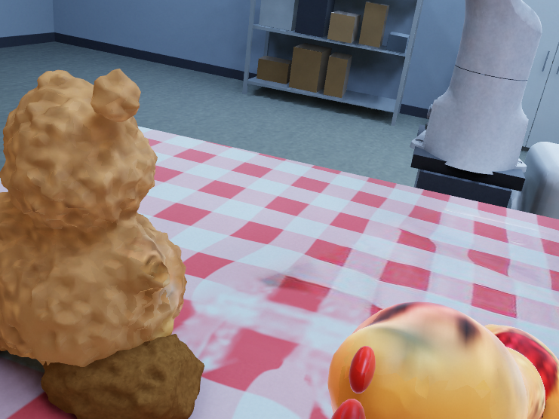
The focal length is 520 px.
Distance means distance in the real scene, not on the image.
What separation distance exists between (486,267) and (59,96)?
1.376 feet

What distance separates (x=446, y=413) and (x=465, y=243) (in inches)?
20.43

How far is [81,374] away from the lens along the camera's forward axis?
0.961 ft

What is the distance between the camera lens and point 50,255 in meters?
0.287

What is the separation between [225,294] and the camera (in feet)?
1.404

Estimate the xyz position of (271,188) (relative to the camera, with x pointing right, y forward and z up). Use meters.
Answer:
(-0.008, 0.637, 0.025)

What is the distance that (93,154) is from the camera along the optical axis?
0.264 m

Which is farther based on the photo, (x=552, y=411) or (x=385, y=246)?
(x=385, y=246)

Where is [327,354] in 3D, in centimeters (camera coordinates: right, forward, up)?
(3.5, 37.3, -10.4)

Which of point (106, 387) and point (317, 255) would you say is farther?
point (317, 255)

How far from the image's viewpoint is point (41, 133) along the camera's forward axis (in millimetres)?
259

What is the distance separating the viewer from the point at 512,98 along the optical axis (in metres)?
0.722

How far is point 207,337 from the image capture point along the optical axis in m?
0.378

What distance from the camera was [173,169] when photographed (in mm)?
656

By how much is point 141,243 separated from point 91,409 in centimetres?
9.4

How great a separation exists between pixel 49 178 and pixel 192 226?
0.270 m

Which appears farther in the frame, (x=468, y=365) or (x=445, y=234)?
(x=445, y=234)
